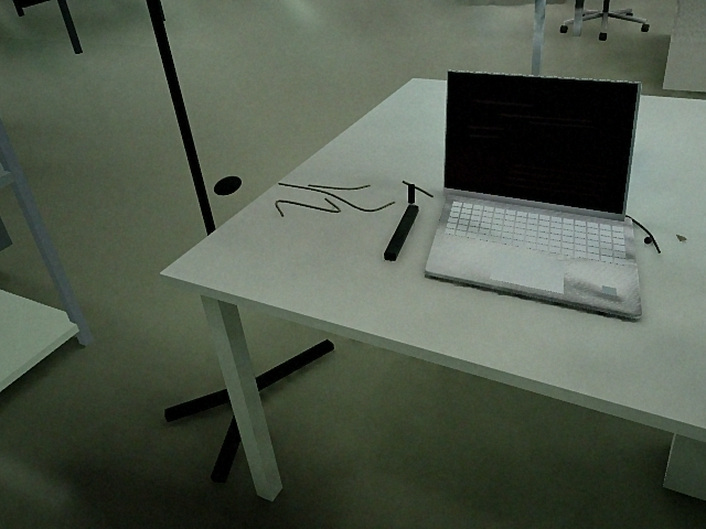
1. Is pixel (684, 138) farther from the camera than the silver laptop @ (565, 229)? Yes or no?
Yes
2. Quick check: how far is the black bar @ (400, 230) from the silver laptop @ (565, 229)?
Around 0.32 metres
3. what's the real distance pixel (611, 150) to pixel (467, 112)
Around 0.30 metres
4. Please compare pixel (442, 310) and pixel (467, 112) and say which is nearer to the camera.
Pixel (442, 310)
